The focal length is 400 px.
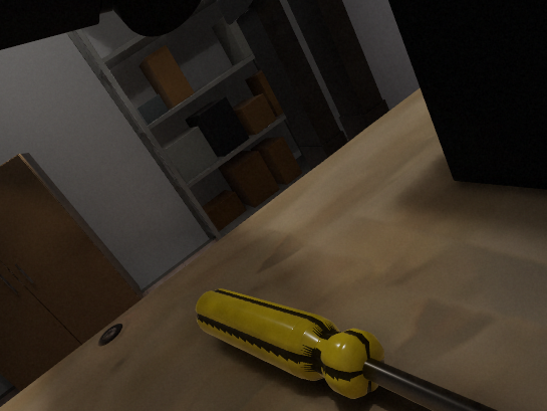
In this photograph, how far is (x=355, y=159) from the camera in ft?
0.70

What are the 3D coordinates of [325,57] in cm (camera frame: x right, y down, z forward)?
(8.0, -23.4, 70.4)

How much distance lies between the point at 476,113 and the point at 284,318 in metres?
0.08

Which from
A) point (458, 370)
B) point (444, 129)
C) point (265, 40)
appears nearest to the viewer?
point (458, 370)

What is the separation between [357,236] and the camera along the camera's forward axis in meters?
0.15

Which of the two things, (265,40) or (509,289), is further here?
(265,40)

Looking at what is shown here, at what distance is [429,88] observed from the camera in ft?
0.44

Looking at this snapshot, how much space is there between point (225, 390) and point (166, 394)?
25 mm

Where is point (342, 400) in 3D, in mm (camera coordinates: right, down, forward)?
(16, 46, 91)

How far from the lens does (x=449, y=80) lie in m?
0.13

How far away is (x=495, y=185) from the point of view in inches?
5.36

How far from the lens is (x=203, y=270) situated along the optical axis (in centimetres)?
19.2

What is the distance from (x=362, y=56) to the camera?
0.69 meters

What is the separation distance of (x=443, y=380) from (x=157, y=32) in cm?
50.0

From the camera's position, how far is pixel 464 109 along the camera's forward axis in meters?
0.13

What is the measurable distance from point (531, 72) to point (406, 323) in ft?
0.22

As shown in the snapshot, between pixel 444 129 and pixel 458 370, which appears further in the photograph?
pixel 444 129

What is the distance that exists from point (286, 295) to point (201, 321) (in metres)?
0.03

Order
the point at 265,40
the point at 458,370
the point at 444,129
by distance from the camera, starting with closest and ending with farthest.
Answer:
1. the point at 458,370
2. the point at 444,129
3. the point at 265,40

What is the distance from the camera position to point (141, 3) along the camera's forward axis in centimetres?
44.5

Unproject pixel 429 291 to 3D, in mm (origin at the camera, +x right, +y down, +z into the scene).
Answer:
(40, 24, 109)

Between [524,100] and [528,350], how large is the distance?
2.47 inches
